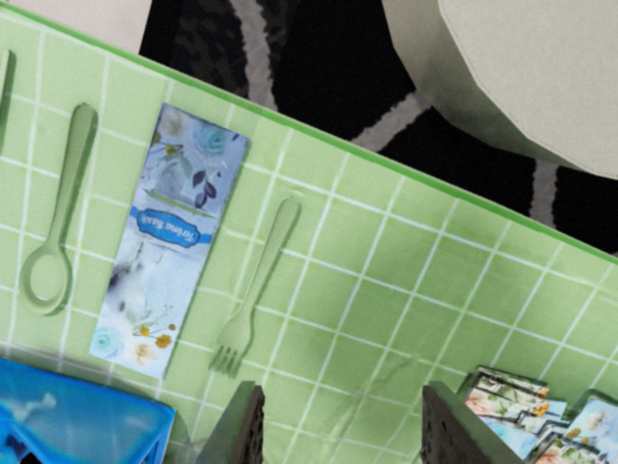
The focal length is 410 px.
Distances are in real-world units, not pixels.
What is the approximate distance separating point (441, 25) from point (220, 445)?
1.180ft

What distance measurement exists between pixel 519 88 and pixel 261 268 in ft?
0.853

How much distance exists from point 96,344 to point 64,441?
0.068m

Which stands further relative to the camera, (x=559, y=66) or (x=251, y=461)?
(x=559, y=66)

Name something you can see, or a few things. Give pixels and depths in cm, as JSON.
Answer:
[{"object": "green fork", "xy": [275, 239], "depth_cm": 29.4}, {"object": "blue floral packet", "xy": [207, 148], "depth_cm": 26.9}, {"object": "green spoon", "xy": [84, 110], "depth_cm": 27.0}]

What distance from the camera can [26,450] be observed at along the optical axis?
304mm

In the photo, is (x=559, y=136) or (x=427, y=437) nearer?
(x=427, y=437)

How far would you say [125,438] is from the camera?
306 millimetres

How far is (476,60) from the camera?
0.340 m

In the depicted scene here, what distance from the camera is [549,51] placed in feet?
1.104

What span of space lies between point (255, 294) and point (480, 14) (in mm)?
282

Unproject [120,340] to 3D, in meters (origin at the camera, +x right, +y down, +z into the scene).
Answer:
(-0.146, 0.084, 0.321)

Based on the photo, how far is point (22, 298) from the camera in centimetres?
31.1

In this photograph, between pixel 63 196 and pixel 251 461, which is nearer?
pixel 251 461

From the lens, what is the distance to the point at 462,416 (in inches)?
3.75

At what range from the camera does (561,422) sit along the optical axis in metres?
0.329

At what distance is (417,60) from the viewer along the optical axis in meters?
0.470

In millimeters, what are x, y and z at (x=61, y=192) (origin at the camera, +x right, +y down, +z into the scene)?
(-171, -28, 287)
